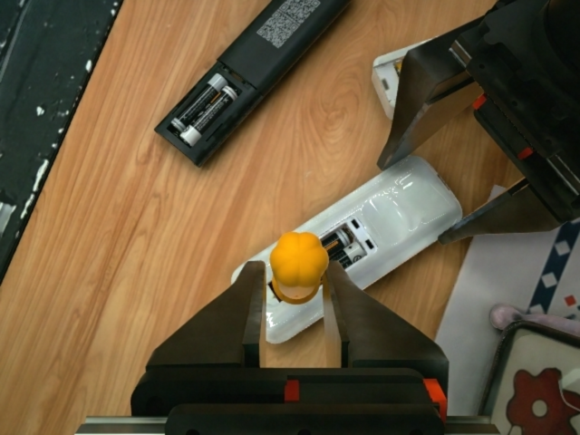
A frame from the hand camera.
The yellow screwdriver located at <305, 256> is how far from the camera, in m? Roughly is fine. The depth is 0.13m.
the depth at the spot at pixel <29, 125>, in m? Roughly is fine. 0.33m, roughly.
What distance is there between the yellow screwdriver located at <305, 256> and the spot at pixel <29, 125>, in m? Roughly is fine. They're about 0.27m apart.
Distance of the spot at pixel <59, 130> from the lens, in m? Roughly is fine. Approximately 0.33m.
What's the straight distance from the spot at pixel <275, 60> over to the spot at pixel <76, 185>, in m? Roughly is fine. Just about 0.15m.
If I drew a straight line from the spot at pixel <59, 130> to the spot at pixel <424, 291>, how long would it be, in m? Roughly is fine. Straight line: 0.25m.
